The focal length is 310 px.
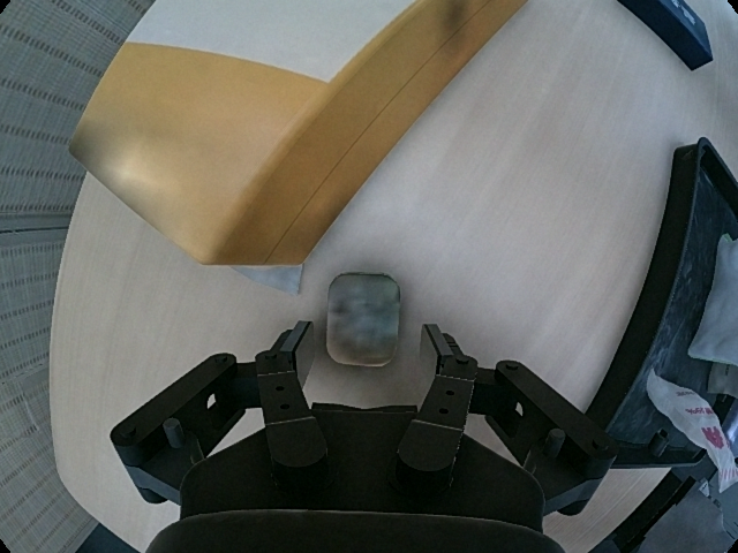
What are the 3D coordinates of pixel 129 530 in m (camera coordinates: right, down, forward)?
(-0.330, 0.351, 0.234)

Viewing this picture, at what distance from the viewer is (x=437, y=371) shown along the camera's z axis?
0.118 m

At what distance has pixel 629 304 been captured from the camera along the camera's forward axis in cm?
17.7

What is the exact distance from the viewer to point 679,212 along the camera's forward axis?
14.5cm

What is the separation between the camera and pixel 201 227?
0.339 ft

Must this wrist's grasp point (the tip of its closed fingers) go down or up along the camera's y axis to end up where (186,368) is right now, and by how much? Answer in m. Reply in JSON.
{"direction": "down", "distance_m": 0.031}

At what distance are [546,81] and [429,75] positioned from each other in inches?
3.60

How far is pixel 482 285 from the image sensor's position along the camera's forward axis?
0.175 metres

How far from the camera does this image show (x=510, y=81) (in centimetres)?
15.4

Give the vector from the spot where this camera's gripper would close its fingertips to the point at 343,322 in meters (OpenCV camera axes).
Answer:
(-0.013, -0.008, 0.015)

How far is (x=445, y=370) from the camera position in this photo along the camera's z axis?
10.3cm

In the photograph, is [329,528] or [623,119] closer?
[329,528]

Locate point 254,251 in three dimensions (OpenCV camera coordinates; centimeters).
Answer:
(-4.9, -1.1, 12.7)

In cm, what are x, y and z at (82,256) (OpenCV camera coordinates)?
(-22.8, -1.6, 17.4)

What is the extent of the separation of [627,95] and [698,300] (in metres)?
0.195

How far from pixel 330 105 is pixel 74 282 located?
25.3 centimetres

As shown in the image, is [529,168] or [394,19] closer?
[394,19]

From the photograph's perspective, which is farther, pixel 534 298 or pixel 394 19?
pixel 534 298

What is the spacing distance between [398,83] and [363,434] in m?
0.136

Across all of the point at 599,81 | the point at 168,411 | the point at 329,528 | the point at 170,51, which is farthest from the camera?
the point at 599,81

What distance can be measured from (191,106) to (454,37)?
12.9 centimetres

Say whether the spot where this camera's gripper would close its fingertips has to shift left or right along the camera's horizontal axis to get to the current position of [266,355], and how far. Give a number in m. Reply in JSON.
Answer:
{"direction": "left", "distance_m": 0.036}

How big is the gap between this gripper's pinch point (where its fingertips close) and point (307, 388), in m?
0.064

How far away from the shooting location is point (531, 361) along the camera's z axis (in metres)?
0.183

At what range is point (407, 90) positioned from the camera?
0.130 m

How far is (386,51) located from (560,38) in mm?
161

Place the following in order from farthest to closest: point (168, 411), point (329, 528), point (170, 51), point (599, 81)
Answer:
1. point (599, 81)
2. point (170, 51)
3. point (168, 411)
4. point (329, 528)
